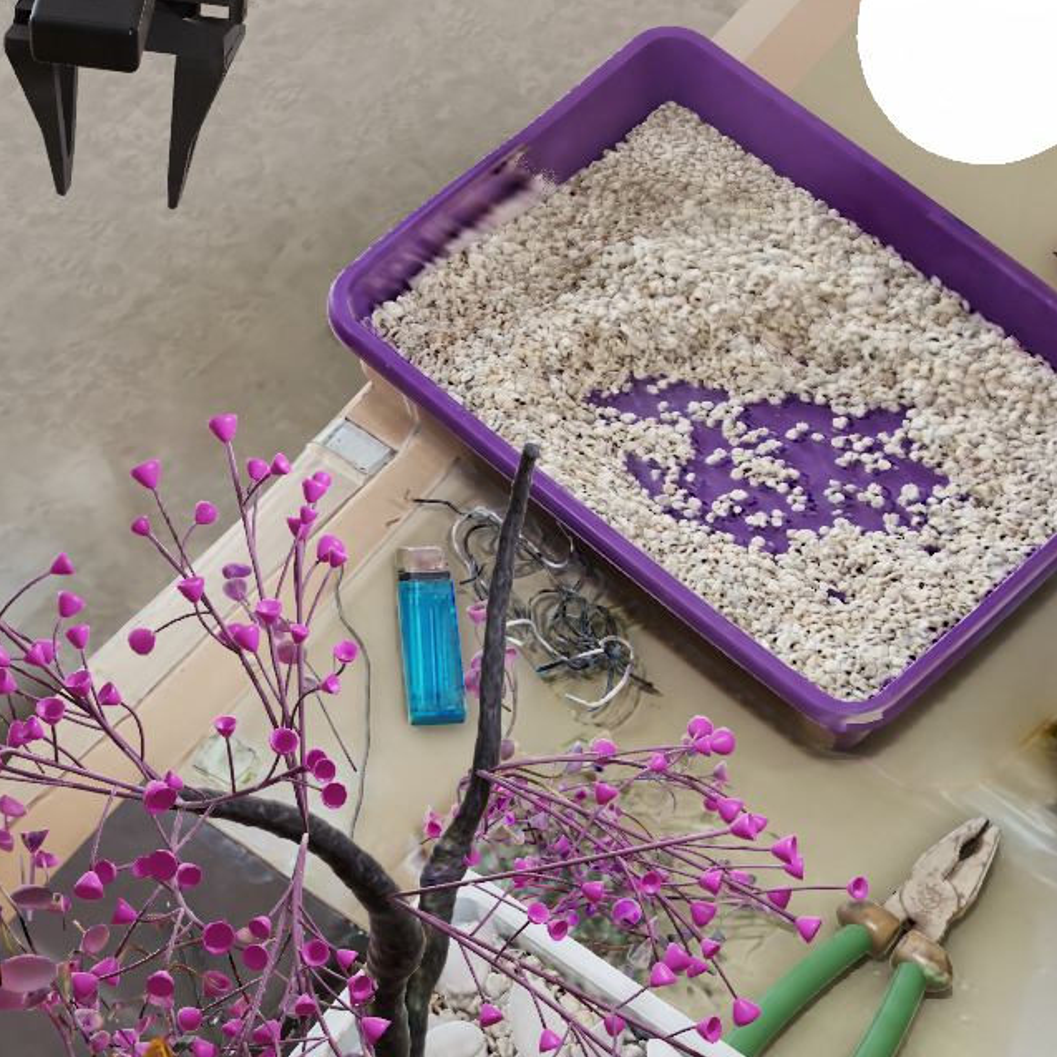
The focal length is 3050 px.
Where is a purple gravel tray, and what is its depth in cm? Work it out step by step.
Pixel: (787, 490)
Endpoints: (491, 154), (1031, 593)
Apparent size = sqrt((1031 - 491)^2 + (593 - 154)^2) = 696 px
Physical size ≈ 32.2 cm
Depth = focal length * physical size / apparent size = 3050 * 32.2 / 696 = 141.1 cm
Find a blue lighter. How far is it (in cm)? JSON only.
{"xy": [425, 593], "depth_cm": 130.4}
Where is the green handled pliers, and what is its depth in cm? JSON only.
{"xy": [928, 883], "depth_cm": 124.2}
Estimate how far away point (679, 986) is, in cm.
123.2
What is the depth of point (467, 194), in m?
1.369
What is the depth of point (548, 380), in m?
1.358
